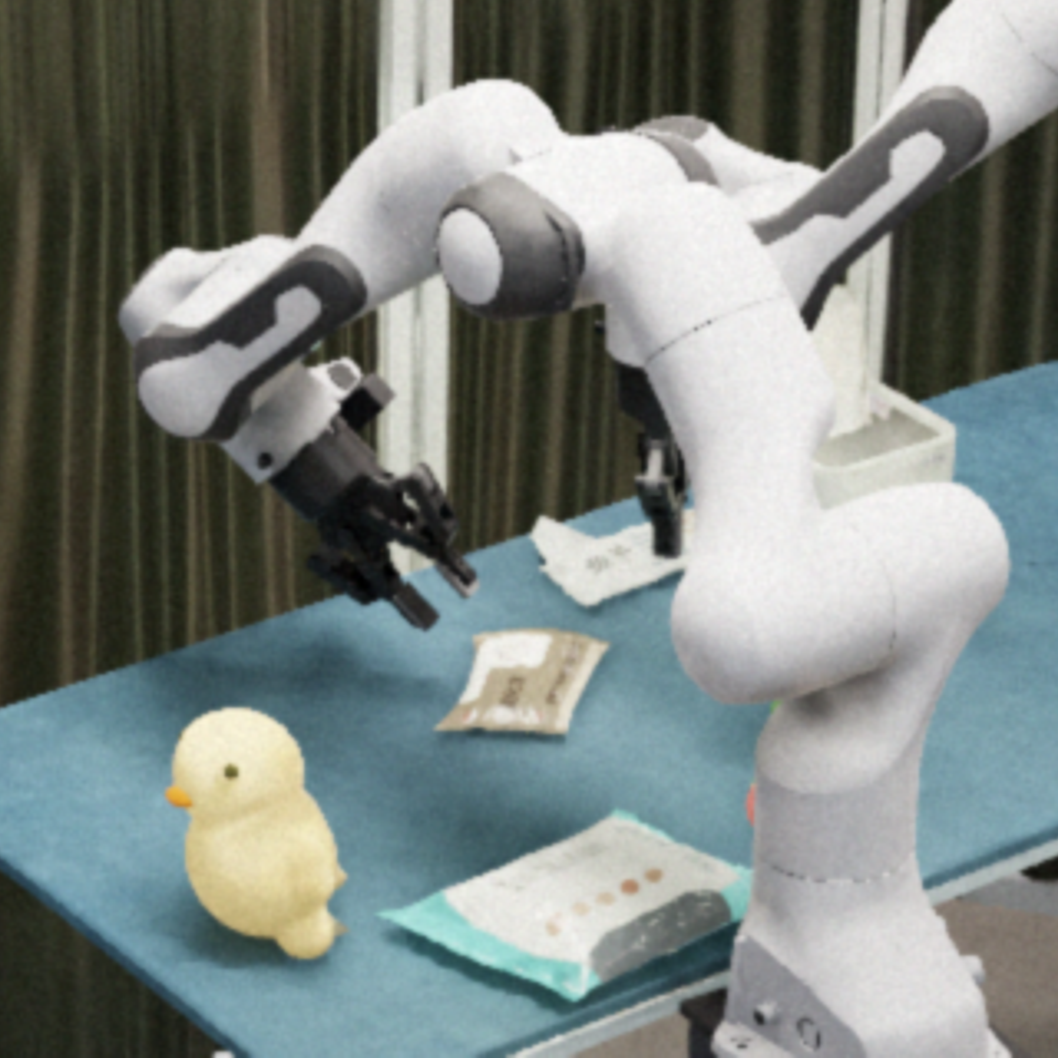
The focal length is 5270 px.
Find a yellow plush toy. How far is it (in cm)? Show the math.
Location: (269, 864)
Opposite edges: (209, 714), (296, 954)
Apparent size = √((296 - 209)² + (954 - 714)²) = 255 px
Real size ≈ 18.2 cm
Distance = focal length · real size / apparent size = 5270 · 18.2 / 255 = 376.1 cm
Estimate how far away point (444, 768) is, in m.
4.005
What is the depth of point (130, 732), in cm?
406.3
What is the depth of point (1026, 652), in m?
4.158
